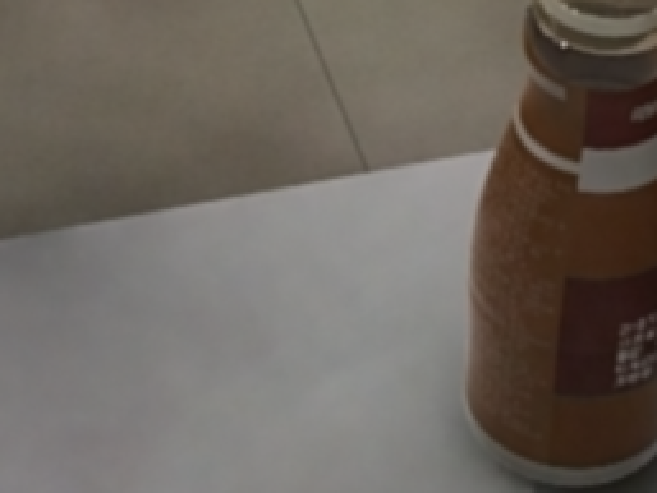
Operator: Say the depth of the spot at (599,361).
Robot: 1.6 ft.
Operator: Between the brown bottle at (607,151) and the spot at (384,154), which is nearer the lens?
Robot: The brown bottle at (607,151).
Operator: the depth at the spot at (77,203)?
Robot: 5.6 ft.
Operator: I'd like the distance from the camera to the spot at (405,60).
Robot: 6.0 ft.
